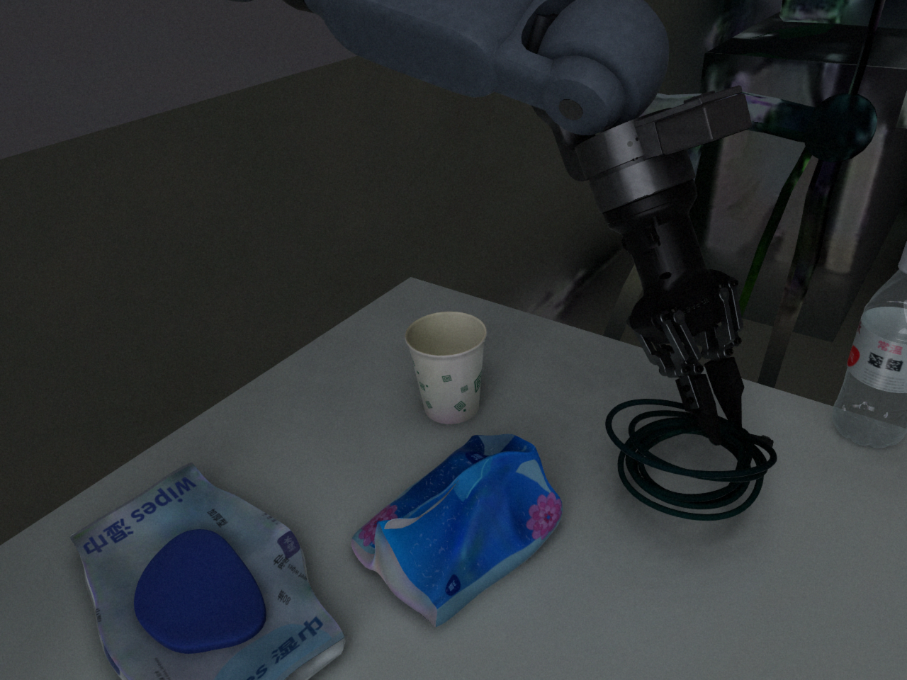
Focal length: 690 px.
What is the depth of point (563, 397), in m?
0.656
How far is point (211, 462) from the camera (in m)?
0.608
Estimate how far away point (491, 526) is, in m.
0.490
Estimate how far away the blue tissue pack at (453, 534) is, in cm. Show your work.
Actual span ≈ 14.2 cm
Edges: (388, 587), (542, 463)
Apparent span = √((542 − 388)² + (587 − 463)²) = 198 px
Distance = focal length × actual span / apparent span = 690 × 14.2 / 198 = 49.5 cm
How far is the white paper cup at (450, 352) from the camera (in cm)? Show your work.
Actual span ≈ 10.3 cm
Edges: (439, 312), (469, 419)
Apparent span = √((469 − 439)² + (419 − 312)²) = 111 px
Distance = focal length × actual span / apparent span = 690 × 10.3 / 111 = 64.0 cm
